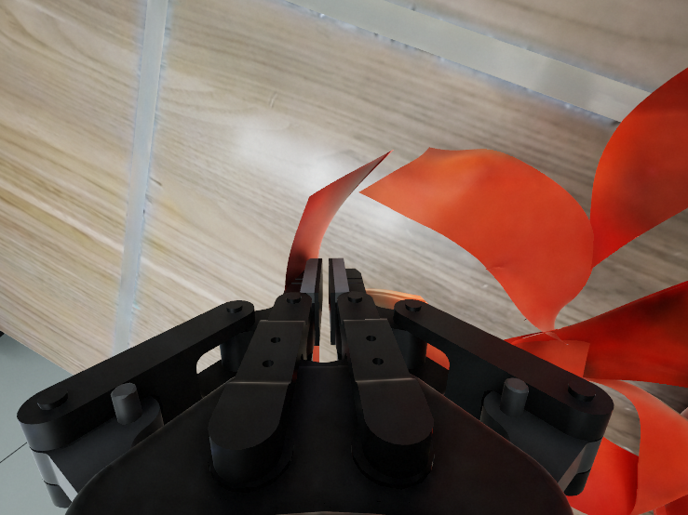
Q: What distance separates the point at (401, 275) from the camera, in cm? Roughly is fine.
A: 26 cm
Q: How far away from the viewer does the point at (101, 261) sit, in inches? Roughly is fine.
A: 14 in
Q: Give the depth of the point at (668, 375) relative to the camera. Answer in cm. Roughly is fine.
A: 14 cm
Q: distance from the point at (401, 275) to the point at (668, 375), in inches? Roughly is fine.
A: 6 in
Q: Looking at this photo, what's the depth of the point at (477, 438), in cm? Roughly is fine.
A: 7 cm
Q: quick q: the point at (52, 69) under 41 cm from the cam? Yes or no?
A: yes
